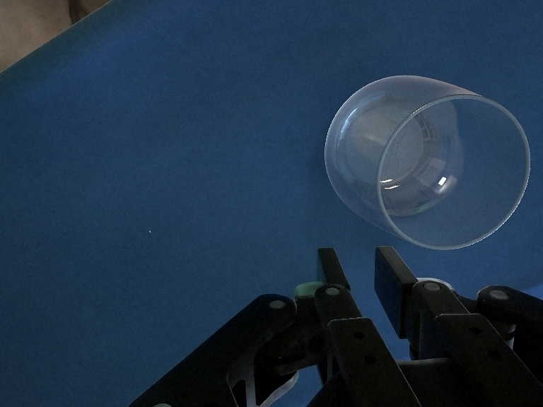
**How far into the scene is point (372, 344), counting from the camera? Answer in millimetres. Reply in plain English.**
The z-distance from the camera to point (372, 344) is 92 mm.

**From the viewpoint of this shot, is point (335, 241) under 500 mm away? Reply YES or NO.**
YES.

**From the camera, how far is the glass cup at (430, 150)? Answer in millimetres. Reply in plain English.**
By my estimate, the glass cup at (430, 150) is 269 mm from the camera.

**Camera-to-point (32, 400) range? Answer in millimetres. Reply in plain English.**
The camera depth at point (32, 400) is 336 mm.

